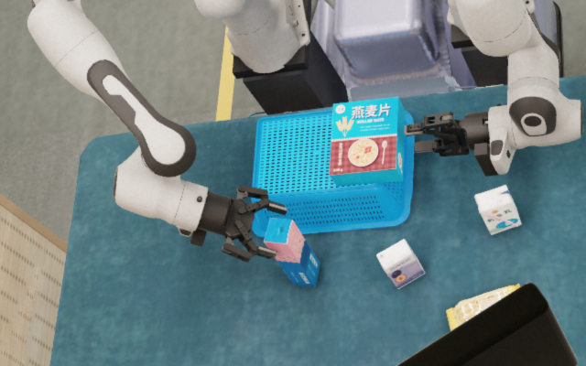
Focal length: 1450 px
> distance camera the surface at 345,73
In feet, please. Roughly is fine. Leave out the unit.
11
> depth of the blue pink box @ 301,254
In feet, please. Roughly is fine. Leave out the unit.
9
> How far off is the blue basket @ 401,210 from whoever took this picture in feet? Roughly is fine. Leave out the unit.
10
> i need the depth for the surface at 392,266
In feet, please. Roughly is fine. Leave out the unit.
9
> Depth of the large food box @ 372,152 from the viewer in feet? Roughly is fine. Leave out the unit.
9
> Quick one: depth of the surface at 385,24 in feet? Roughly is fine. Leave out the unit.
10
